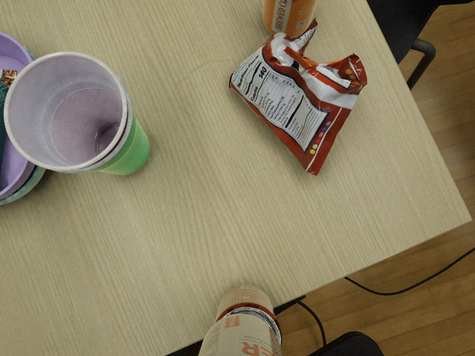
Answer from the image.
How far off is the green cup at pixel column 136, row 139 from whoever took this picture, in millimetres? 308 mm
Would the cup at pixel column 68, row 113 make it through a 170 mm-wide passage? yes
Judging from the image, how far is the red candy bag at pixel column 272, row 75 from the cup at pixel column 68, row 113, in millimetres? 196 mm
